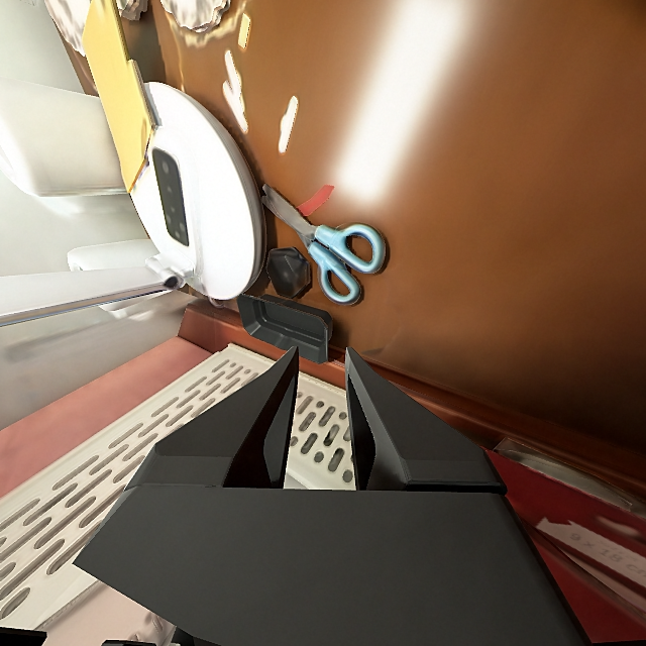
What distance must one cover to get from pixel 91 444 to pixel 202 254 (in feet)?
0.616

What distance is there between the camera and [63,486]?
154 millimetres

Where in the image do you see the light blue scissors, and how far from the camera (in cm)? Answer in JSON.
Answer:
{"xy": [291, 218], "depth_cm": 17.0}

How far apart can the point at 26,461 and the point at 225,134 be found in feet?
1.174

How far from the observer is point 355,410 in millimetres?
98

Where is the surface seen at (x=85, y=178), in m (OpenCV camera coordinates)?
(-0.222, -0.135, 0.200)

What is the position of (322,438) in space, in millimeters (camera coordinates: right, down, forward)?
(0, 95, 176)

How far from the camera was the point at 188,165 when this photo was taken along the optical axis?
162mm

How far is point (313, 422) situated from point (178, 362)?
25.5cm

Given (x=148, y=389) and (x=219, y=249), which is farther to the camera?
(x=148, y=389)

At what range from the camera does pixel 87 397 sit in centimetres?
27.5

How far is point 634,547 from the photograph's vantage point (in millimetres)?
122

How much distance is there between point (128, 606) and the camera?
0.356 feet

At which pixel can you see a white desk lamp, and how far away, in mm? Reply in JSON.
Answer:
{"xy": [206, 212], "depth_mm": 181}

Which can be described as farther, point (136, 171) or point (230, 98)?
point (136, 171)

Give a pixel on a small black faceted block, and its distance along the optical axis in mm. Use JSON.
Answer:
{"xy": [289, 278], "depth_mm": 192}

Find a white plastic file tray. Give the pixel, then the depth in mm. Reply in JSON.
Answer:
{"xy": [35, 609], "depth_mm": 107}

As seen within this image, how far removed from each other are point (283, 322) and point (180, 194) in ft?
0.475

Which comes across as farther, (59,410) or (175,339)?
(175,339)

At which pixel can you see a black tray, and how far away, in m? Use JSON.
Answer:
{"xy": [275, 318], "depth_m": 0.247}

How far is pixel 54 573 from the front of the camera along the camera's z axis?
0.117 metres

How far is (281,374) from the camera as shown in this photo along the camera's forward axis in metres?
0.078
